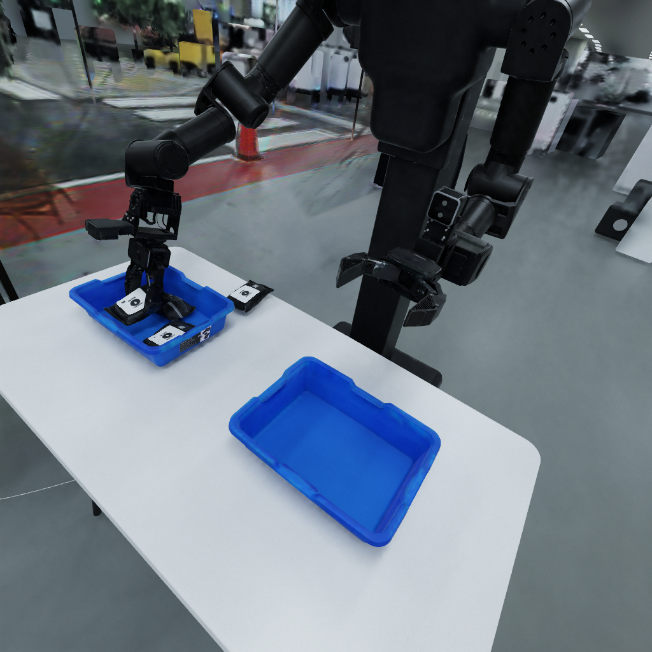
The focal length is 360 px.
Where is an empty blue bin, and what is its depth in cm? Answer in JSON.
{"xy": [361, 474], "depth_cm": 66.2}
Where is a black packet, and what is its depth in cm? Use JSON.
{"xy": [134, 302], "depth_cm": 85.0}
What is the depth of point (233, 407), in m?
0.744
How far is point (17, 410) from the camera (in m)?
0.680
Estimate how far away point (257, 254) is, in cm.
278.1
